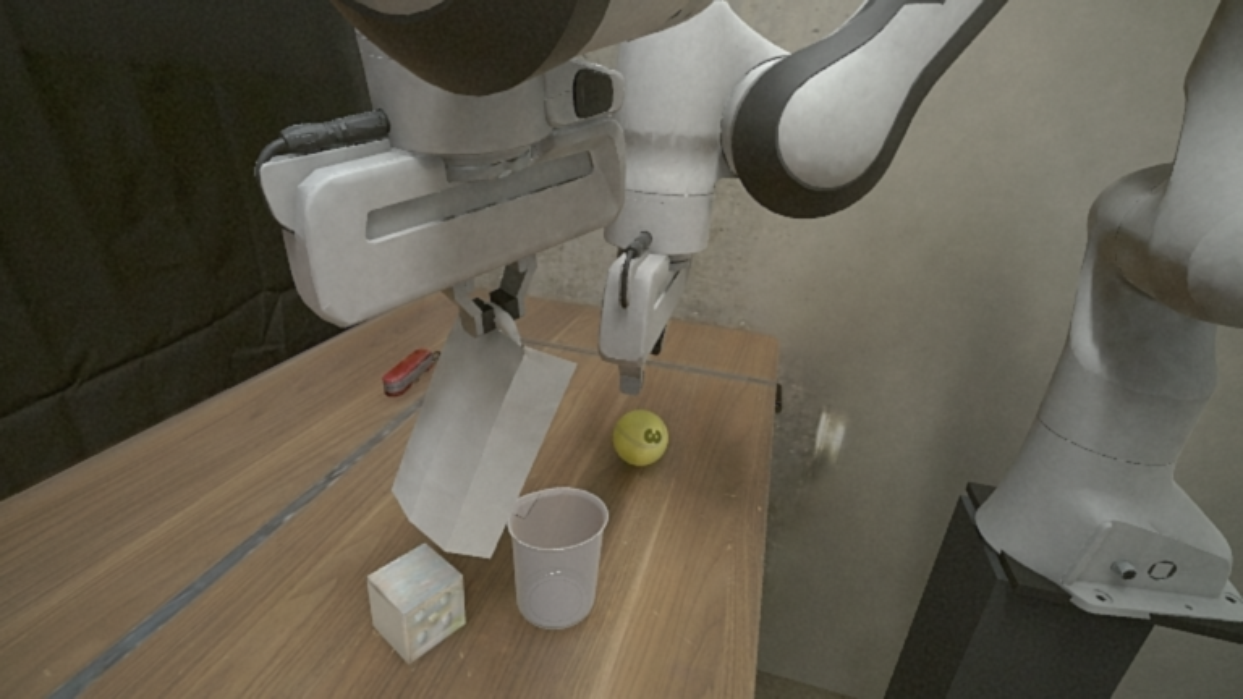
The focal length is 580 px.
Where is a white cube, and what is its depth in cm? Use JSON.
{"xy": [403, 609], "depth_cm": 42.6}
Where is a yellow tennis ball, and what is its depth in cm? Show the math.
Position in the image: (633, 445)
Opposite edges: (621, 418), (660, 457)
Span in pixels = sqrt((660 - 621)^2 + (457 - 418)^2) = 55 px
Actual span: about 6.4 cm
Distance from the camera = focal length * actual span / span in pixels = 580 * 6.4 / 55 = 67.5 cm
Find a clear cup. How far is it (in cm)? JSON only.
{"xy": [554, 534], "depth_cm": 51.9}
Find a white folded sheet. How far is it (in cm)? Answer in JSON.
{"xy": [452, 482], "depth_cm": 37.8}
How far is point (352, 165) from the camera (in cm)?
25.7
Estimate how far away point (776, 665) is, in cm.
141.6
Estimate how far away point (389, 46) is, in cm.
15.3
